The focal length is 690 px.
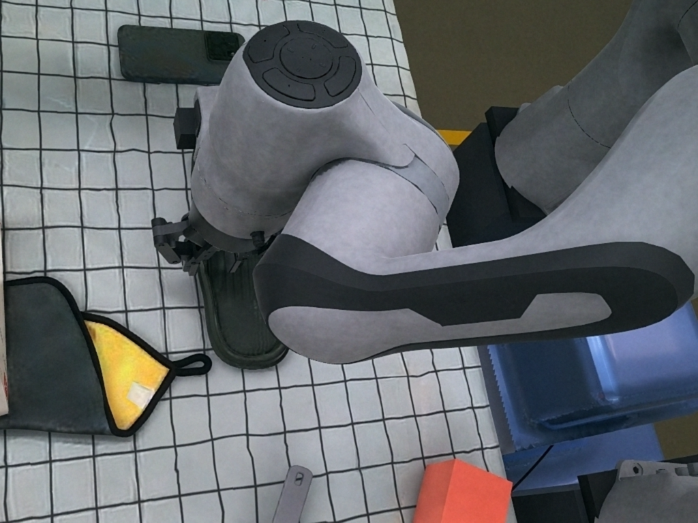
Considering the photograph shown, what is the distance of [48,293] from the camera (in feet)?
2.244

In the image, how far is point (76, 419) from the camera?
0.634m

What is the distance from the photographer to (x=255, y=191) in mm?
482

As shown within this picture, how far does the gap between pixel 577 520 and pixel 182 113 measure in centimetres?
63.8

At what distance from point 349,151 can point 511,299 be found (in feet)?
0.504

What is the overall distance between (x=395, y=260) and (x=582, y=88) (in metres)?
0.525

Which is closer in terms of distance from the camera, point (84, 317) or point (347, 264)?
point (347, 264)

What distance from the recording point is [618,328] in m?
0.347

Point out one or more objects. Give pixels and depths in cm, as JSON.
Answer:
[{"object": "black smartphone", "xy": [194, 47], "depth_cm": 84.9}]

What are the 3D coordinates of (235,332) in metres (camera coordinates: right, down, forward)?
(-0.119, 0.075, 0.729)

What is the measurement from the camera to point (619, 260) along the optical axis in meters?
0.315

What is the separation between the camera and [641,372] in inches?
34.49

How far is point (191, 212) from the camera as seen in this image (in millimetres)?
588

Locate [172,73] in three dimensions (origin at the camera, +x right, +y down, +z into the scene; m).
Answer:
(-0.211, -0.224, 0.826)

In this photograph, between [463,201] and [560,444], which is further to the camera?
[560,444]

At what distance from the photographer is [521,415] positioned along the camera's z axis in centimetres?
99.9

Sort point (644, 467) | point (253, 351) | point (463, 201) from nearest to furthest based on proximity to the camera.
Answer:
point (253, 351)
point (644, 467)
point (463, 201)

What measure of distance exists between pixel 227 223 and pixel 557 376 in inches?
22.54
